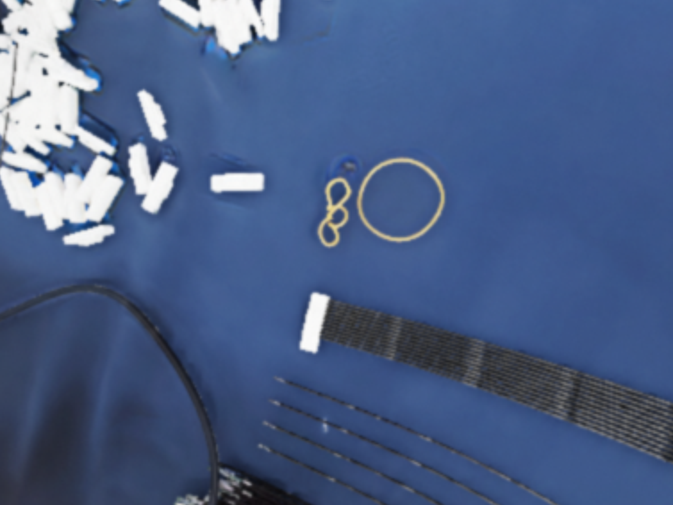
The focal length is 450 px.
the white connector housing seen at [84, 234] depth from viewpoint = 26.1 cm
the surface at [125, 68] ↔ the surface at [113, 15] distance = 3.9 cm
depth of the surface at [113, 15] = 28.2 cm
the surface at [350, 65] camera depth = 24.3 cm
